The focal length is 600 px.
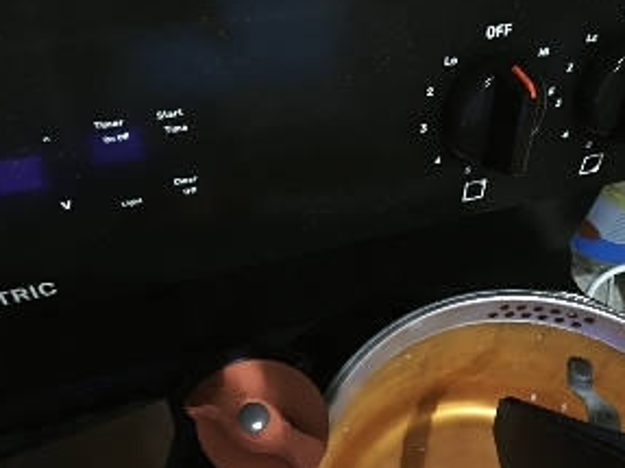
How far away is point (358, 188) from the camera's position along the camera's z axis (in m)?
0.29

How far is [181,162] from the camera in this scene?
0.839ft

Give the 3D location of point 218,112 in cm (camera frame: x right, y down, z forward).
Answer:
(-3.6, -4.8, 24.8)

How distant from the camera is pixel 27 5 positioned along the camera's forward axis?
0.21 m

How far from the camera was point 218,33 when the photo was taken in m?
0.23

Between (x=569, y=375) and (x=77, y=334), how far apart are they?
0.904 feet

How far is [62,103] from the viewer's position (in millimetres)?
230

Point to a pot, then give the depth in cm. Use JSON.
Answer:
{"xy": [268, 432], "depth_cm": 23.0}

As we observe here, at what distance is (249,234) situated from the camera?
0.29 meters

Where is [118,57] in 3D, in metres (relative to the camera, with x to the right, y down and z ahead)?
(-0.068, -0.062, 0.228)

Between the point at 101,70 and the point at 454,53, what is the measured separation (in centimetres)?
14.3

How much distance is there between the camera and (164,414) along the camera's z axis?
13.0 cm

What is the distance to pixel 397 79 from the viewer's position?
263mm

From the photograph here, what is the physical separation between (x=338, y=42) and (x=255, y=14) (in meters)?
0.04
